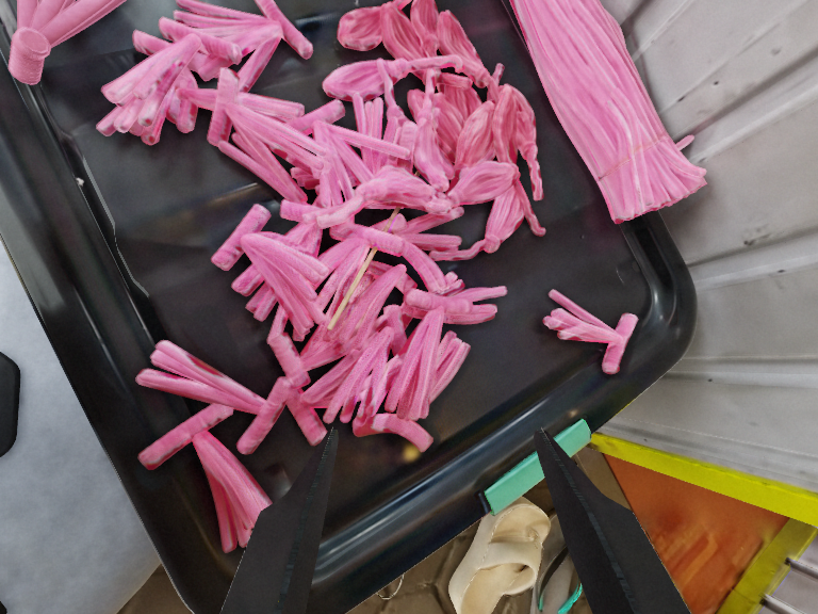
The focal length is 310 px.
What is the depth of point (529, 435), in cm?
25.4
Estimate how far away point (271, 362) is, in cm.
21.9
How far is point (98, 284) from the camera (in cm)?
20.4
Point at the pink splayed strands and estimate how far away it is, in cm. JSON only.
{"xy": [203, 387], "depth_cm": 19.6}
